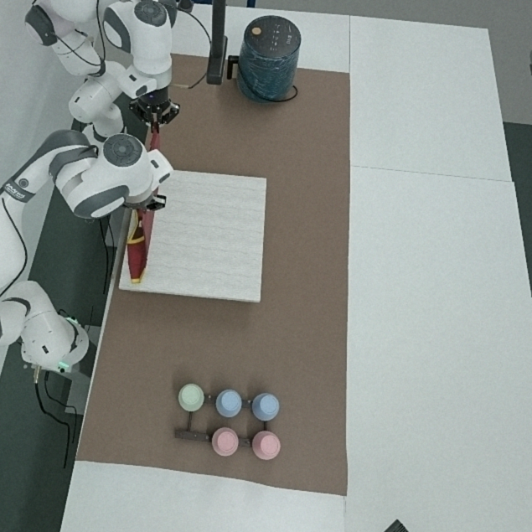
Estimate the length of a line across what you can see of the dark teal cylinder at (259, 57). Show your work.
Actual size: about 22.2 cm
Edges: (239, 53), (297, 65)
Apparent size = sqrt((297 - 239)^2 + (65 - 53)^2) = 59 px
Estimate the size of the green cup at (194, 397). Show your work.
Actual size: about 7.3 cm
Edges: (178, 397), (203, 397)
Apparent size = 203 - 178 = 25 px
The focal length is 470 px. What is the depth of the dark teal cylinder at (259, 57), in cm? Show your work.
Distance = focal length * actual size / apparent size = 470 * 22.2 / 59 = 176.8 cm
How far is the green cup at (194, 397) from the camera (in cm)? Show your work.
Distance = focal length * actual size / apparent size = 470 * 7.3 / 25 = 137.2 cm
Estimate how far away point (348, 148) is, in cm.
184.9
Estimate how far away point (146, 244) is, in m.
1.353
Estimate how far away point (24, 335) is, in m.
1.264
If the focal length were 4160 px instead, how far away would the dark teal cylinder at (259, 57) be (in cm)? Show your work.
Distance = focal length * actual size / apparent size = 4160 * 22.2 / 59 = 1565.3 cm
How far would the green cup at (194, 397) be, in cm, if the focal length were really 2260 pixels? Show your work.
Distance = focal length * actual size / apparent size = 2260 * 7.3 / 25 = 659.9 cm
